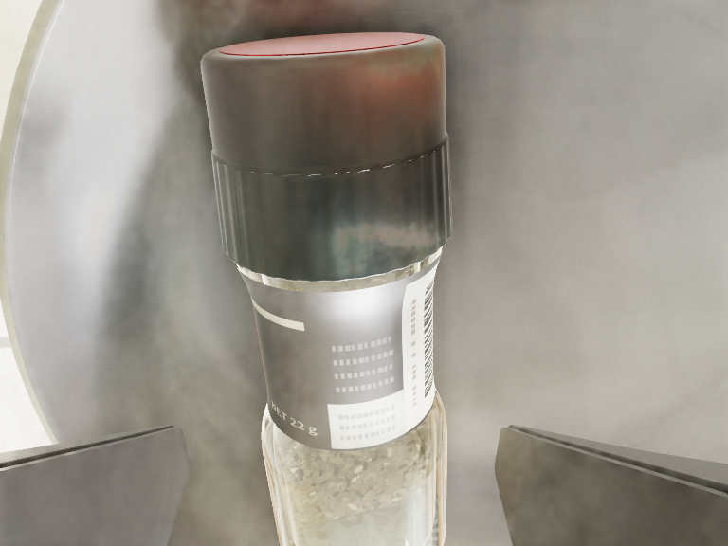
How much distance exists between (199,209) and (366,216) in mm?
57

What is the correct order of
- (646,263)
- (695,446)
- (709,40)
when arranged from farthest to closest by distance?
(695,446), (646,263), (709,40)

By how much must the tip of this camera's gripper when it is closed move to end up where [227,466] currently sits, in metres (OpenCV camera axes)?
(-0.033, 0.020, 0.047)

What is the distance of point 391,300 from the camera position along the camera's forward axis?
0.10m

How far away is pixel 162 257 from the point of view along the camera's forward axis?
0.13m

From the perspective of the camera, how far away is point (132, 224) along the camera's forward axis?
0.12m

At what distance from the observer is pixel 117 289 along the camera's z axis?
12.2 cm

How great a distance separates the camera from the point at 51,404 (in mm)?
110

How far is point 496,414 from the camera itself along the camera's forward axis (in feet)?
0.52

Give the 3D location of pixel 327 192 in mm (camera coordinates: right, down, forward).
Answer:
(-5, -12, 84)

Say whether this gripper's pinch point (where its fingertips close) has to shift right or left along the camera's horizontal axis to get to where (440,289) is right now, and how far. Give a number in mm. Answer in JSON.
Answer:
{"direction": "right", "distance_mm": 23}

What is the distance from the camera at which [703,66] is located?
11.3 centimetres

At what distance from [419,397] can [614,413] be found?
72 mm

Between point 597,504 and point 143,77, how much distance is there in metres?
0.10

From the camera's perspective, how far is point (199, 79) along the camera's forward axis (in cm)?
11.0

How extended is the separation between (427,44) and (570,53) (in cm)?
4.3

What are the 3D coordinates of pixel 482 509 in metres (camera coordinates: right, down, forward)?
(0.036, 0.072, 0.171)

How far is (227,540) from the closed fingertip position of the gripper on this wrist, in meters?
0.06

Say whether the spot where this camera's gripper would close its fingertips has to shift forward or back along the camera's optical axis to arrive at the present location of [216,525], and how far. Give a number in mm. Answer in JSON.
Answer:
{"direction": "forward", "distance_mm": 40}

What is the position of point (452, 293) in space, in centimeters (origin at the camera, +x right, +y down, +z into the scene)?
(2.2, 0.5, 14.1)

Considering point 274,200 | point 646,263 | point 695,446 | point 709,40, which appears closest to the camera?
point 274,200

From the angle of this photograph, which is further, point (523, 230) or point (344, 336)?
point (523, 230)

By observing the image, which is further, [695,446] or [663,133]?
[695,446]

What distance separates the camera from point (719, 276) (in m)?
0.13

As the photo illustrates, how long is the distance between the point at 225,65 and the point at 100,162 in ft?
0.12

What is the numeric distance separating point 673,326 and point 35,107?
0.471 ft
